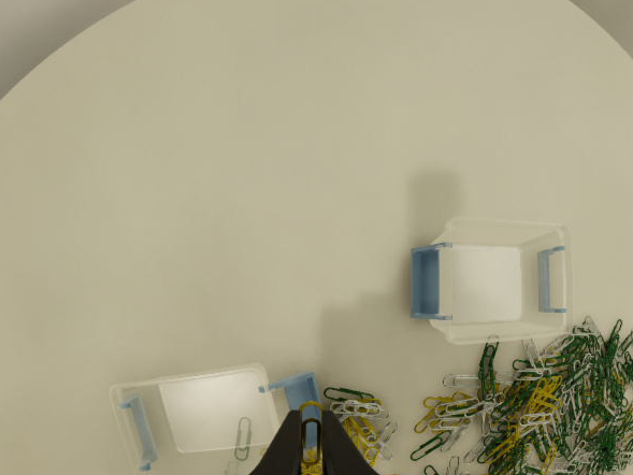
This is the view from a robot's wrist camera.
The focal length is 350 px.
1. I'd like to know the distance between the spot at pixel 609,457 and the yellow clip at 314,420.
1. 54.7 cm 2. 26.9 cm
2.
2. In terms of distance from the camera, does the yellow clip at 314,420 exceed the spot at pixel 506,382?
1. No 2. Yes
1.
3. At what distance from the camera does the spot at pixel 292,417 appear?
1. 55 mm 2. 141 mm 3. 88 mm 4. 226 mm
3.
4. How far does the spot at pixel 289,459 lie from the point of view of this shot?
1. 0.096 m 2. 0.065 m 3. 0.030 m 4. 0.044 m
2.
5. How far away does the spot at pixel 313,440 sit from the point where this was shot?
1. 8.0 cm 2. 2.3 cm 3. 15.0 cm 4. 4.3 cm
3.
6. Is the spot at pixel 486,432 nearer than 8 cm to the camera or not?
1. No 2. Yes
1.
